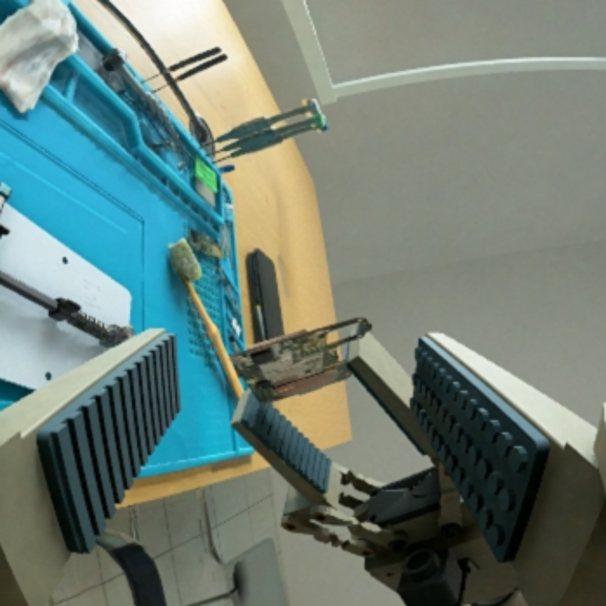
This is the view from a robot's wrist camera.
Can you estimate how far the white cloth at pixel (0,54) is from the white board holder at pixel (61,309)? 144 millimetres
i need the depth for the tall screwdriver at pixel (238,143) 392 millimetres
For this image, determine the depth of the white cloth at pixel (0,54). 155 millimetres
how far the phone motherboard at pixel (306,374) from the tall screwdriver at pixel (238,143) 314 millimetres
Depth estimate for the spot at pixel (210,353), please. 363 millimetres
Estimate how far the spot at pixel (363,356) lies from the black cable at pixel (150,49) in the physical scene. 321 millimetres
